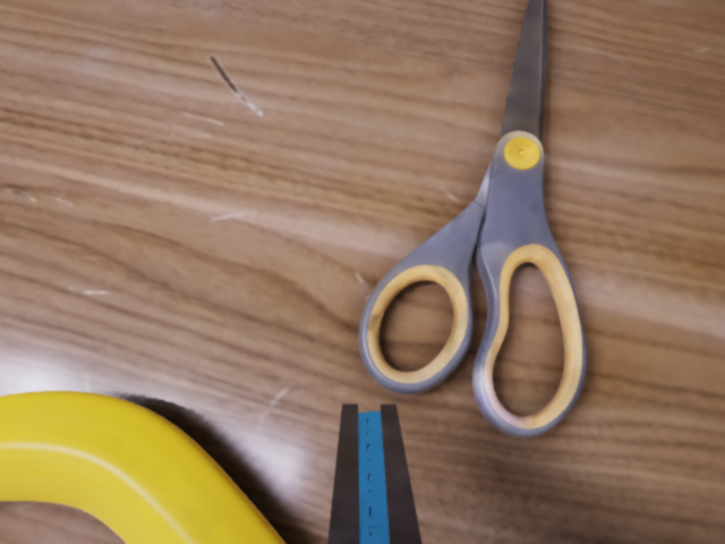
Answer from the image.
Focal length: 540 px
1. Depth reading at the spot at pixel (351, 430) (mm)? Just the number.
115
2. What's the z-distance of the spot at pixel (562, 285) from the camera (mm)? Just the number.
206
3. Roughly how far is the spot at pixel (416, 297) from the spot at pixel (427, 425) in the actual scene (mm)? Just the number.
49
